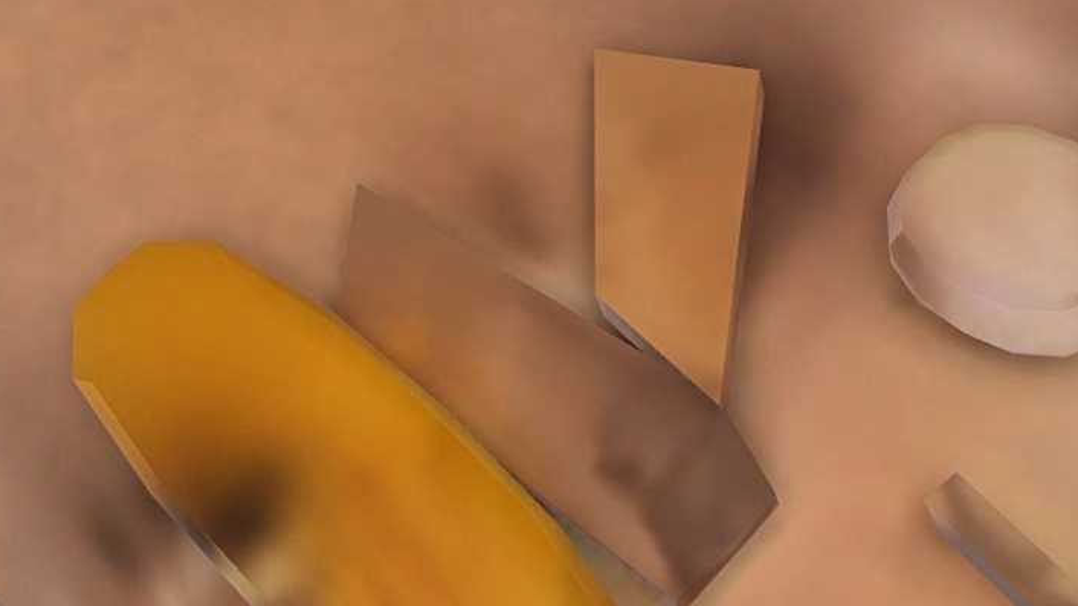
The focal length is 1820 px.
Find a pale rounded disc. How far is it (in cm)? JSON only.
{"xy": [1036, 205], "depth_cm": 56.6}
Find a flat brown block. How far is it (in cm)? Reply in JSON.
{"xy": [632, 458], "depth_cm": 59.3}
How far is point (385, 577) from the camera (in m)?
0.567
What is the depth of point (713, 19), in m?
0.701
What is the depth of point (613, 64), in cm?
68.6
